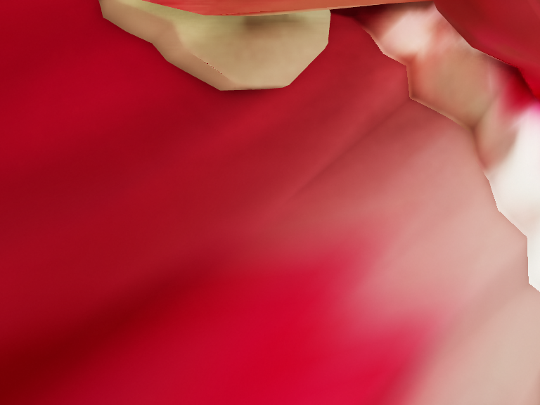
Question: How far is pixel (171, 131) from where the picture was taken? (in centimeters)
Answer: 3.8 cm

Question: Please compute the straight-line distance between pixel (156, 107) and pixel (271, 318). (in centimeters)
Answer: 2.5 cm

Question: Please tell me the depth of pixel (129, 59) as seen from the camera. (in centimeters)
Answer: 4.0 cm

